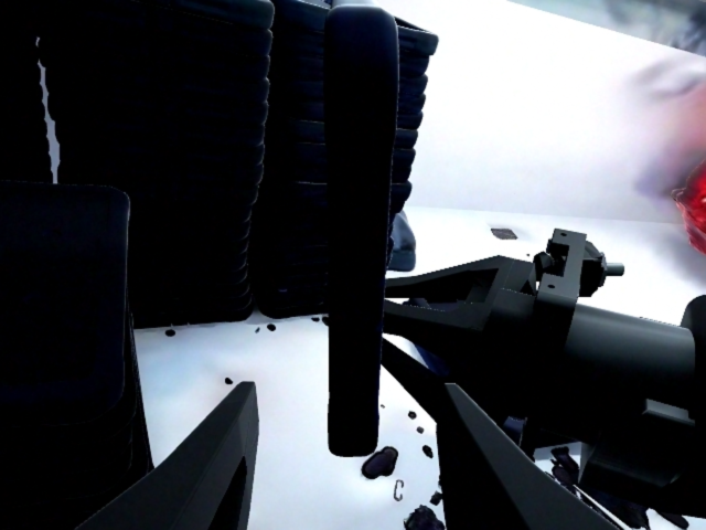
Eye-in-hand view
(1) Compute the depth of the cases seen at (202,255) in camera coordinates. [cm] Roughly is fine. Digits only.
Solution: 45
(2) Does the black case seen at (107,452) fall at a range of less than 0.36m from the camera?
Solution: yes
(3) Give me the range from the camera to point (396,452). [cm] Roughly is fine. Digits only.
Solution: 42
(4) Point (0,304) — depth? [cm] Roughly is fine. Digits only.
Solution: 25
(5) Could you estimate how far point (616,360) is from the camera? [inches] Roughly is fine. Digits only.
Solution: 8
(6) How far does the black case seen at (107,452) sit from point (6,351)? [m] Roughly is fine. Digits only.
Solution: 0.06
